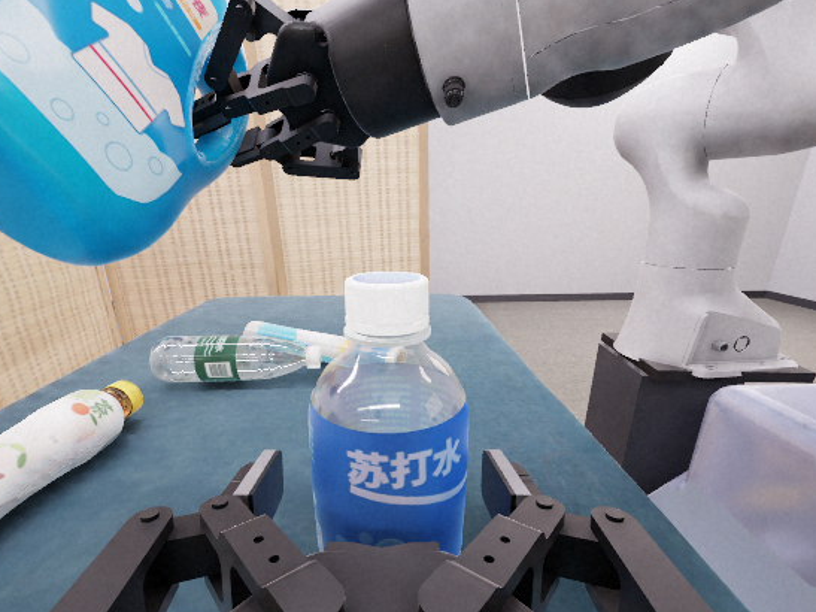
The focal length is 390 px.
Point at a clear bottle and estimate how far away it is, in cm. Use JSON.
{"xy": [202, 363], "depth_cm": 51.9}
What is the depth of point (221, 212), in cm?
112.7
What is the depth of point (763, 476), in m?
0.40
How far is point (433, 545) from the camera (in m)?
0.10
